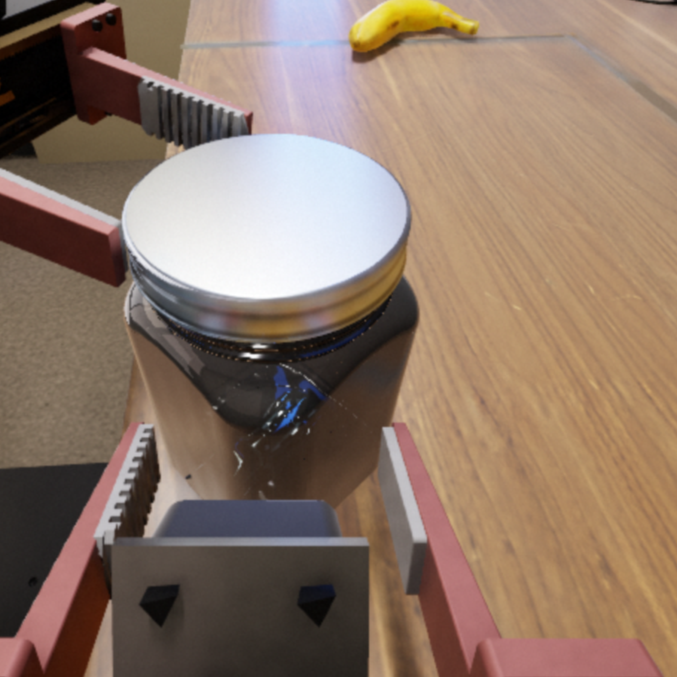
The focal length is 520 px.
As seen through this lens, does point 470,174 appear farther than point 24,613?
No

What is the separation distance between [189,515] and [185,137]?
15.6cm

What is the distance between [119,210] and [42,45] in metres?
1.796

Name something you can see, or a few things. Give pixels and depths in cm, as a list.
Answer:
- banana [393, 11]: 59.3 cm
- silver jar lid [210, 271]: 12.6 cm

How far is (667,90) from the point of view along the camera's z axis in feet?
1.826

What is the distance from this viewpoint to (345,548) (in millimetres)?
56

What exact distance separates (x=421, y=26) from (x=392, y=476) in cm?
64.6

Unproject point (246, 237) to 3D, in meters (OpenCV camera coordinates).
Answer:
(-0.025, -0.027, 0.136)

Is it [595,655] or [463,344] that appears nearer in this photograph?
[595,655]

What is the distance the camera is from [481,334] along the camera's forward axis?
310mm

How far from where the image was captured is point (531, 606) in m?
0.214

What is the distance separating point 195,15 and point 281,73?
218 millimetres

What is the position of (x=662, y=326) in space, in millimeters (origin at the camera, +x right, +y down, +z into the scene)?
(186, -7, 325)

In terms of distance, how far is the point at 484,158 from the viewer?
445mm

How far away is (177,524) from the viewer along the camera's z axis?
0.063m

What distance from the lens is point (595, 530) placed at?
0.779ft

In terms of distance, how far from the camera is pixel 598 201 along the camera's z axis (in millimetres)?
411

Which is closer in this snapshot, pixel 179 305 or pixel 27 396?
pixel 179 305
